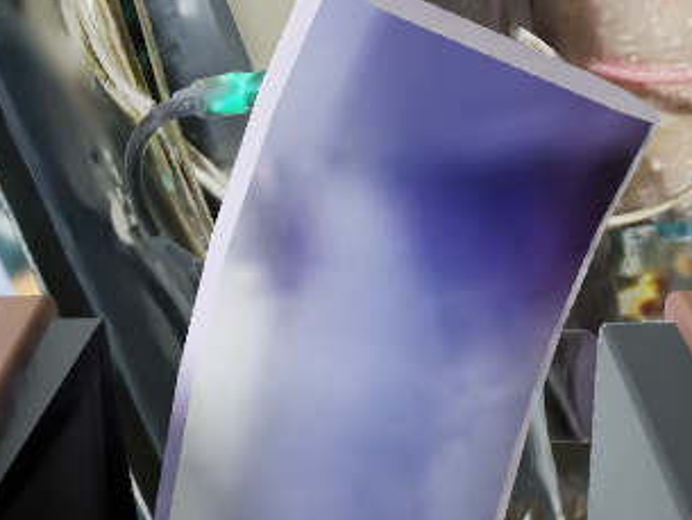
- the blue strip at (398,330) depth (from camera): 5.6 centimetres
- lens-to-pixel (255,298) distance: 5.6 centimetres
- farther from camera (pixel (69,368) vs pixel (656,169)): pixel (656,169)
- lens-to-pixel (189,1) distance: 50.6 centimetres
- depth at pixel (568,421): 40.7 centimetres
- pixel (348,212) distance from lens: 5.5 centimetres
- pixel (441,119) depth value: 5.4 centimetres
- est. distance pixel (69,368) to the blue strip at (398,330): 1.3 centimetres
